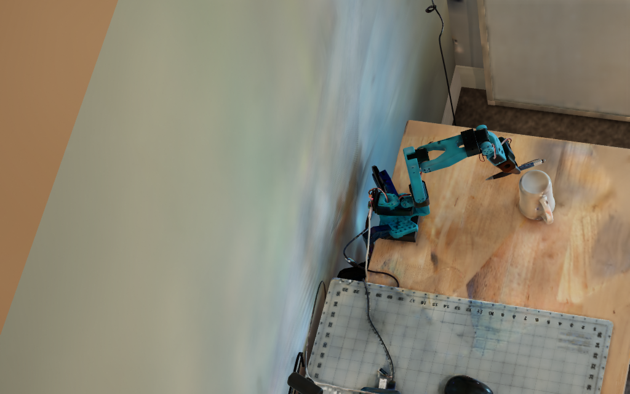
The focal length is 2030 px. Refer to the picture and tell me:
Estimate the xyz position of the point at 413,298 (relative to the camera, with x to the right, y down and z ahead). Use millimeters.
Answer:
(216, 223, 4478)

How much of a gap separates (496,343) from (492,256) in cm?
21.9

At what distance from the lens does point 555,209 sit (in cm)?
455.0

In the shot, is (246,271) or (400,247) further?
(400,247)

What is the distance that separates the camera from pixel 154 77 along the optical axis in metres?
3.25

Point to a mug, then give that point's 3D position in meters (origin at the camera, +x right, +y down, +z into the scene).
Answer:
(538,197), at (0.491, 0.002, 4.470)

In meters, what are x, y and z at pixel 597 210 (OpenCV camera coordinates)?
(0.630, 0.031, 4.534)

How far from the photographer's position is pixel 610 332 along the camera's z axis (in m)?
4.37

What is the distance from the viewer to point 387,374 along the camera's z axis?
4.39m

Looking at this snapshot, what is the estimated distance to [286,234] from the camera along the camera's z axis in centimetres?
420.2

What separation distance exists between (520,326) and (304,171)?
1.941 feet

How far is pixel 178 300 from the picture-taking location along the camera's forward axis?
3.53m

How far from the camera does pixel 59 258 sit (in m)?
2.95

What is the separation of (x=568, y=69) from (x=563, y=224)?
1110mm

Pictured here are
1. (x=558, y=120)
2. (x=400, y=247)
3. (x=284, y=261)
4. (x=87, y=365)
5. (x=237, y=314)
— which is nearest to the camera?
(x=87, y=365)

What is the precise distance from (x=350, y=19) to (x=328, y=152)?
30.1 cm

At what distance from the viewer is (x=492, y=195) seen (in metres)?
4.59

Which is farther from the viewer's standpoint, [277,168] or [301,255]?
[301,255]
